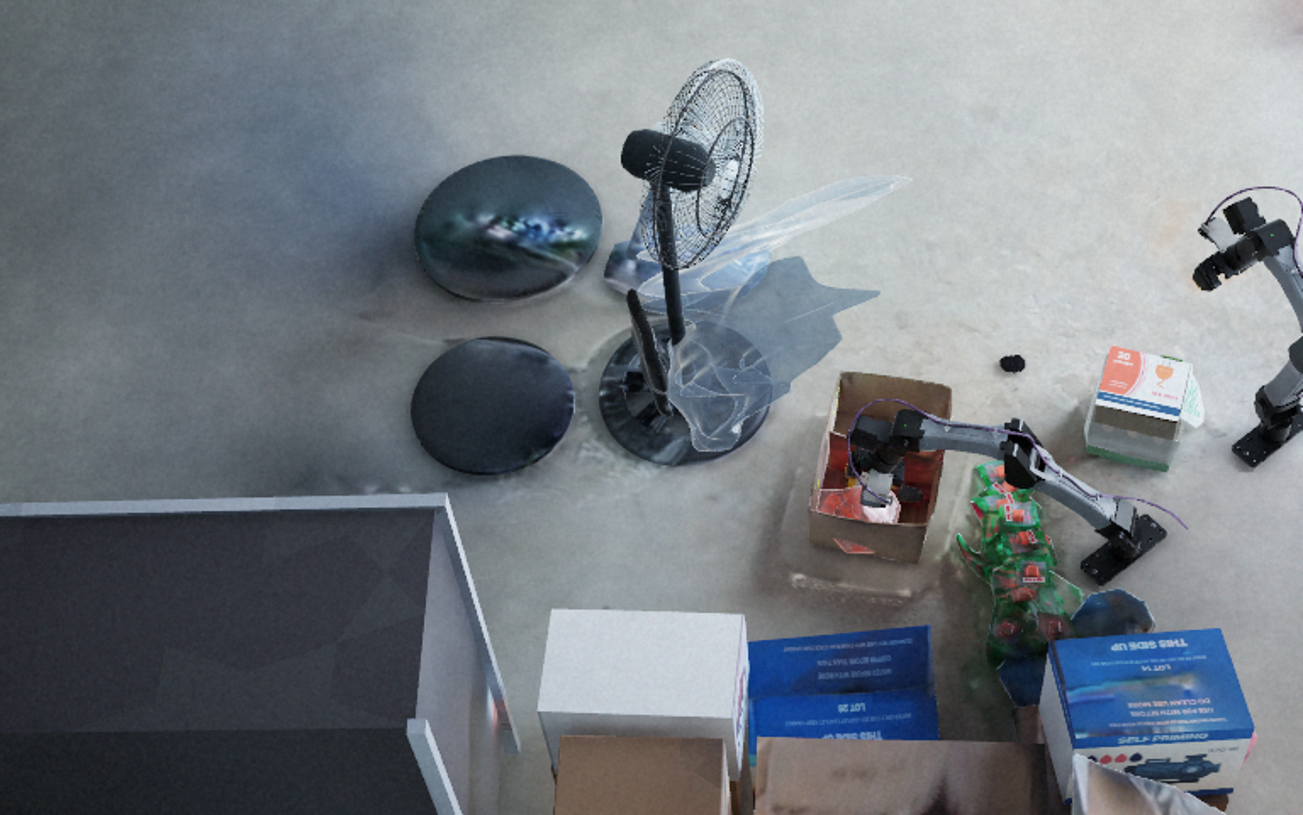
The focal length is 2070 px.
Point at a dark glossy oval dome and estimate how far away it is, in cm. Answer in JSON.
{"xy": [474, 211], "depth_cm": 509.8}
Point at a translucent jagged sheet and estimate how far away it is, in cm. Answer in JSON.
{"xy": [715, 335], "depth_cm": 446.3}
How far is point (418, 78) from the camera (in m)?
5.42
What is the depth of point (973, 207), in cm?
504.1
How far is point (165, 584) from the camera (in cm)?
347.1
